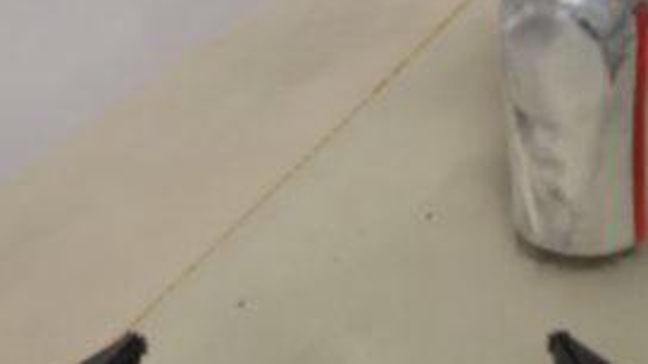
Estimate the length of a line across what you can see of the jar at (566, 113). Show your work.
Actual size ≈ 4.7 cm
Opposite edges: (508, 113), (647, 113)
Apparent size = 647 - 508 = 139 px
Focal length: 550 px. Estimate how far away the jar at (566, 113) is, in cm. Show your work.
Distance = focal length × actual size / apparent size = 550 × 4.7 / 139 = 18.6 cm
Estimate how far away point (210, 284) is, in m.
0.303
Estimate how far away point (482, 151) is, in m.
0.307
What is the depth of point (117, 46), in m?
0.687
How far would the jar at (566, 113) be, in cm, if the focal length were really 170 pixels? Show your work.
Distance = focal length × actual size / apparent size = 170 × 4.7 / 139 = 5.7 cm
